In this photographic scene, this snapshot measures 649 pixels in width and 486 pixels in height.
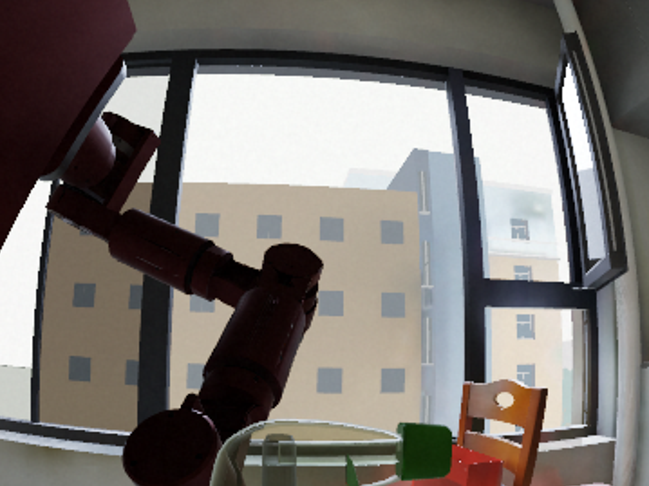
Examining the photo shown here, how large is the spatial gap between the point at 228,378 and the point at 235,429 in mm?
38

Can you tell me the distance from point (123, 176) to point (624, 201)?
177.6 centimetres

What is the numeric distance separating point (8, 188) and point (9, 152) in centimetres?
3.3

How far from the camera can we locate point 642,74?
142.6cm

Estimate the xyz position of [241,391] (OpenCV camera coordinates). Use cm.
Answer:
(-5.9, 10.5, 30.7)

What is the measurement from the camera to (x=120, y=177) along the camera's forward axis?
57.5 cm

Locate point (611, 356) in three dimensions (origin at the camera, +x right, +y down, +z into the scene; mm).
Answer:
(1199, 437, 1592)

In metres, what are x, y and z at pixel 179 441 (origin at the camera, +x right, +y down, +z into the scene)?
(-0.081, 0.111, 0.230)

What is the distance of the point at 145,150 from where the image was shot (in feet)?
1.973

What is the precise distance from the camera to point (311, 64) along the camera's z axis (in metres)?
1.880

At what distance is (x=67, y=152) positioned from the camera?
15.13 inches

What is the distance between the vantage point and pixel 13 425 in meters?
1.342

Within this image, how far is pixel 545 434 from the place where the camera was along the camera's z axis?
1569 mm

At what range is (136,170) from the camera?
0.599m

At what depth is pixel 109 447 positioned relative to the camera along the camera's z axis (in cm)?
135.4
